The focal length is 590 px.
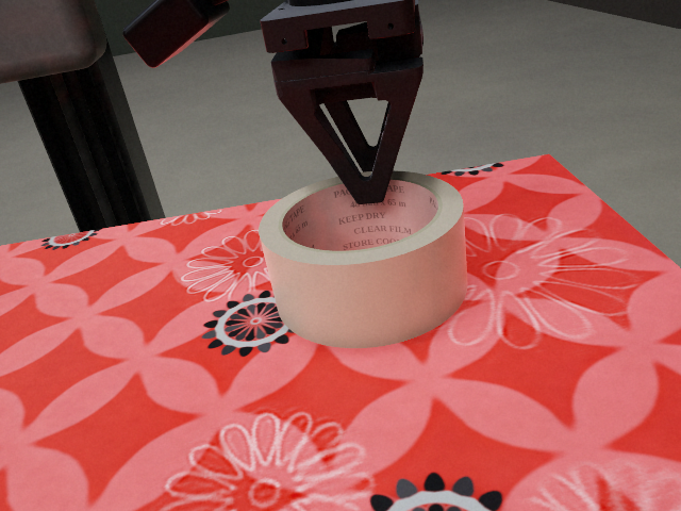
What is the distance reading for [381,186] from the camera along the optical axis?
1.013 feet

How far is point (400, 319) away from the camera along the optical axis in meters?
0.266

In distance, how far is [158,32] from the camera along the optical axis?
11.24 inches

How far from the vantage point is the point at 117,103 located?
2.634 feet

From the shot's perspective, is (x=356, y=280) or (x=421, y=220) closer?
(x=356, y=280)

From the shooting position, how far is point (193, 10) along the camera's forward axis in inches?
10.96

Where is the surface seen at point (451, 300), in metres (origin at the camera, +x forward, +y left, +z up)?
(0.280, -0.052, -0.021)

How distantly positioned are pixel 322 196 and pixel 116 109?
1.877 ft

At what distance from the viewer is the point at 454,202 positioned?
11.24 inches

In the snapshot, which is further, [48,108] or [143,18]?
[48,108]

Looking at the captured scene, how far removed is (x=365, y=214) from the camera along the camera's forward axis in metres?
0.337

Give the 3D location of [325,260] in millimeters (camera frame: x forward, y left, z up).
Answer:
(256, 7, -2)

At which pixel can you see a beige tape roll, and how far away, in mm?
(338, 285), 257 mm

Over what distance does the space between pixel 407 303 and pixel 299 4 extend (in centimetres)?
14.4

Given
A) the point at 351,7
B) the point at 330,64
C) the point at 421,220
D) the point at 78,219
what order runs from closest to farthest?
the point at 351,7, the point at 330,64, the point at 421,220, the point at 78,219

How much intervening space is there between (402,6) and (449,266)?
0.112 meters

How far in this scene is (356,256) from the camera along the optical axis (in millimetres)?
255
